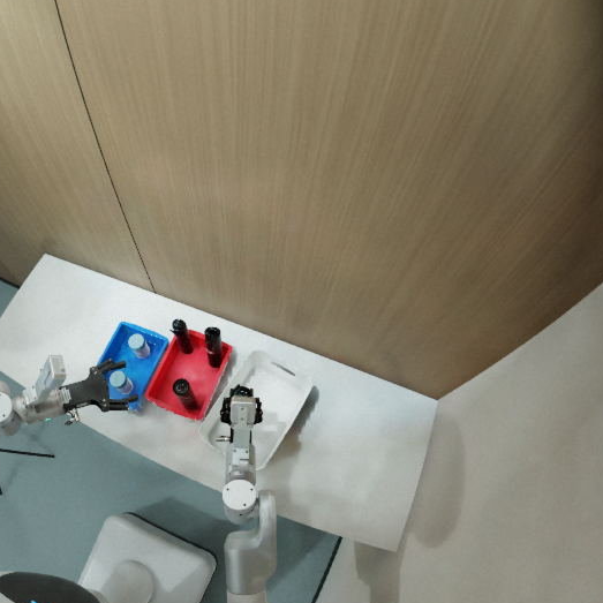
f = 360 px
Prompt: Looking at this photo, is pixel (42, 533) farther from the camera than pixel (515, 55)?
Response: yes

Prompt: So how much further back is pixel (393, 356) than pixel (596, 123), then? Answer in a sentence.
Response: Along the optical axis, pixel (393, 356) lies beyond pixel (596, 123) by 65.9 cm.

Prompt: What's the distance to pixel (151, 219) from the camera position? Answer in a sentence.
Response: From the viewpoint of this photo, pixel (151, 219) is 81.9 cm away.

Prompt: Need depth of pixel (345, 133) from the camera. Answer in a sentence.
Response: As far as I can tell, pixel (345, 133) is 49.4 cm from the camera.

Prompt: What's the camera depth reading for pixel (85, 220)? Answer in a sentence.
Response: The photo places pixel (85, 220) at a depth of 91.0 cm.

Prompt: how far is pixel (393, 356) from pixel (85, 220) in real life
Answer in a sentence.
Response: The estimated distance from pixel (393, 356) to pixel (85, 220) is 98.5 cm.

